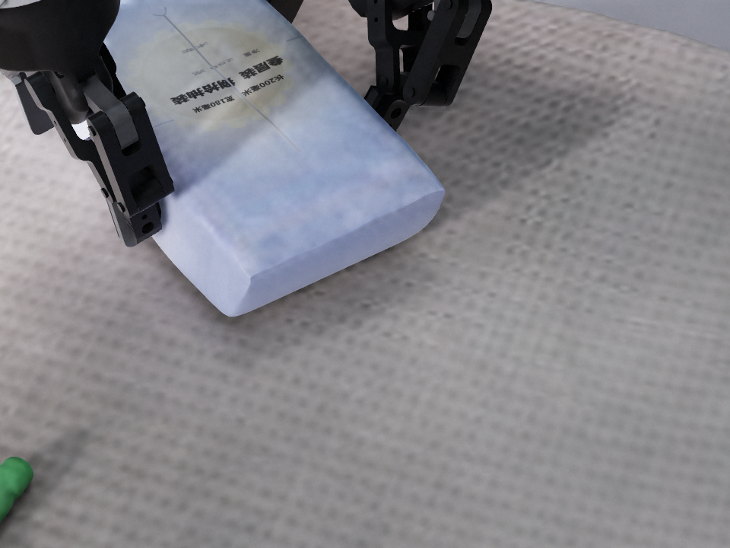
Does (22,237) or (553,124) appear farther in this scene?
(553,124)

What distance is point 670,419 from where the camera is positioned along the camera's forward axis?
3.556 ft

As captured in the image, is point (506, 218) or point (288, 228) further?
point (506, 218)

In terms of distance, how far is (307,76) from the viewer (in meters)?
1.144

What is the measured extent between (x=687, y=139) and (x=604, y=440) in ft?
0.712

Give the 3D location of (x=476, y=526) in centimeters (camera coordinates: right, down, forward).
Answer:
(4.8, 11.0, 103.3)

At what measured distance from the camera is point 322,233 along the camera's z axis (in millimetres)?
1088

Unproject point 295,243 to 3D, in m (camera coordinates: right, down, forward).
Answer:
(-0.032, -0.014, 1.082)

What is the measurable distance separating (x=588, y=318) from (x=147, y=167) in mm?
221

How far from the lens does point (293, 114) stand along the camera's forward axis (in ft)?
3.683

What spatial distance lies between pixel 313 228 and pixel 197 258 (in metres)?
0.058

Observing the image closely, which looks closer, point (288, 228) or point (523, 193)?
point (288, 228)

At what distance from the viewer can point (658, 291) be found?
114.3 cm

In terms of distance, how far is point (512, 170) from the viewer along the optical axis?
1201 millimetres

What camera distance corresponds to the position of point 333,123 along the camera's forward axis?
1120mm

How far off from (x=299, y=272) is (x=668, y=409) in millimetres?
180

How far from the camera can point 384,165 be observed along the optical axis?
1.109 m

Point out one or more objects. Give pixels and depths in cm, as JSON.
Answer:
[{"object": "green knobbly cylinder", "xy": [4, 496], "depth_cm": 101.6}]
